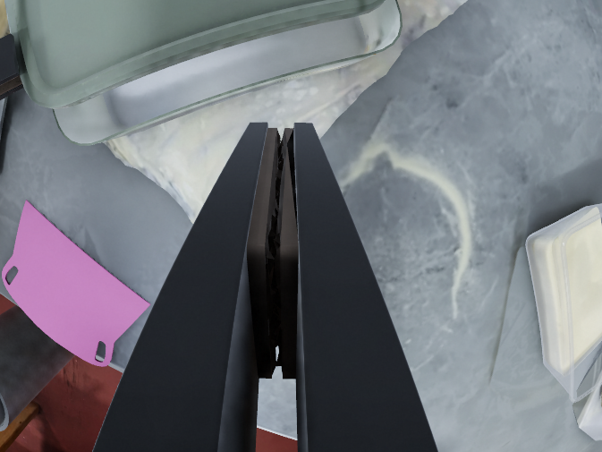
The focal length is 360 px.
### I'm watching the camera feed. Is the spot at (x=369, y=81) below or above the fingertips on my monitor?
Above

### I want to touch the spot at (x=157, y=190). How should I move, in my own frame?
Left: 10.0 cm, down: 8.1 cm, forward: 16.3 cm

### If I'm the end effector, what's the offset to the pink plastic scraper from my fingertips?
Left: 18.3 cm, down: 16.4 cm, forward: 12.6 cm

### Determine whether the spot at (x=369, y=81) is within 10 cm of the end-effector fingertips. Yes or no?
No

